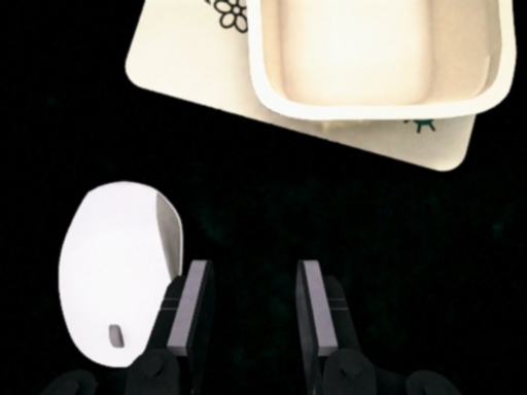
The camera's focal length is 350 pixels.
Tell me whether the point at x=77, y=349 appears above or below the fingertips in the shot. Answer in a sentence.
In the shot, the point at x=77, y=349 is below the fingertips.
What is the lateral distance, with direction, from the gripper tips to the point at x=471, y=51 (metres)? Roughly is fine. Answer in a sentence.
Measured left/right from the fingertips, the point at x=471, y=51 sits 0.11 m to the right.
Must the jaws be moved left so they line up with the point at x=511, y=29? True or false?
false
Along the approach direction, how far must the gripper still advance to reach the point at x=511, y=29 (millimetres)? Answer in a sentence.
Along the gripper's pointing direction, the point at x=511, y=29 lies ahead of the fingertips by 86 mm.
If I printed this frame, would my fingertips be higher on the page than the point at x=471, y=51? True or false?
False.
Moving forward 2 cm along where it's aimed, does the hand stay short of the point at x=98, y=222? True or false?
true
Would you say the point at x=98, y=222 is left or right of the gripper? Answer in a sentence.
To center on the point at x=98, y=222, the arm must translate left.
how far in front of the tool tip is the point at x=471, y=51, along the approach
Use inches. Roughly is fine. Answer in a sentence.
Depth-wise, along the approach, the point at x=471, y=51 lies in front of the fingers by 4 in.
